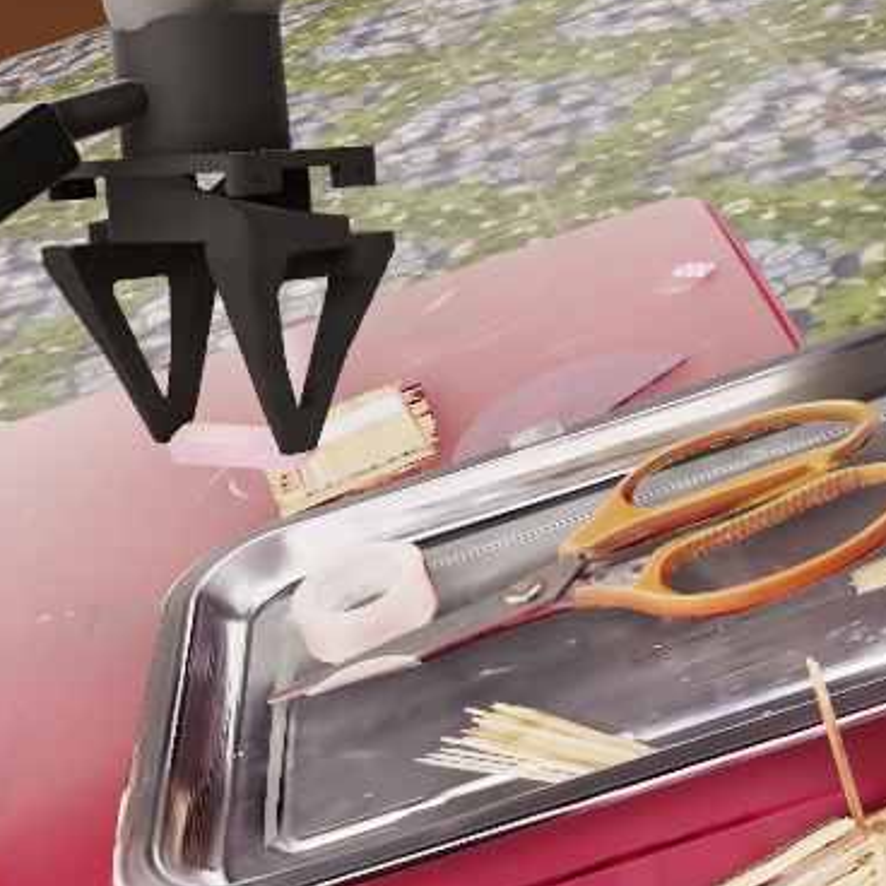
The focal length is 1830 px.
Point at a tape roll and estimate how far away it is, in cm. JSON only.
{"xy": [410, 586], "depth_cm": 60.5}
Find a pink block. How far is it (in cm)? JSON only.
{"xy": [263, 456], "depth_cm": 62.5}
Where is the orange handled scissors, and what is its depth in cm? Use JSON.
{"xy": [805, 475], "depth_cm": 59.0}
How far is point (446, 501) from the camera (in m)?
0.662
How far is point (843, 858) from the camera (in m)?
0.452
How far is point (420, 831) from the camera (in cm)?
49.3
